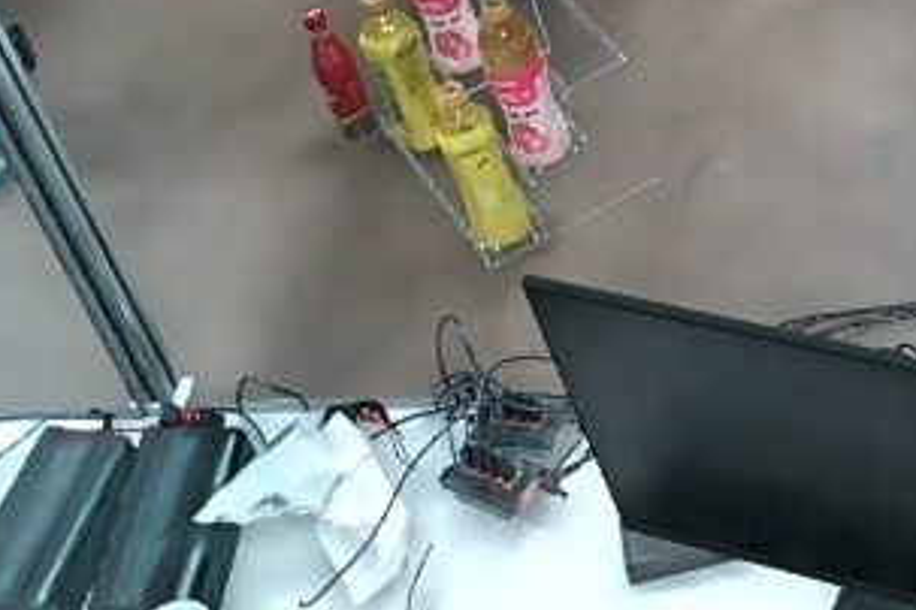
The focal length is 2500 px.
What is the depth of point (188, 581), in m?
2.491
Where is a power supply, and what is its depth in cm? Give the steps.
Position in the image: (170, 484)
Opposite edges: (118, 511), (238, 549)
Size in the image = sqrt((238 - 118)^2 + (549 - 511)^2) = 126 px
Actual size: about 13.2 cm
Distance = focal length * actual size / size in the image = 2500 * 13.2 / 126 = 261.9 cm
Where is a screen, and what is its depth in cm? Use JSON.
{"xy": [826, 433], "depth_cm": 205.0}
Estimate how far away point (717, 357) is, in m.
2.043
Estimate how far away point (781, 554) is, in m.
2.217
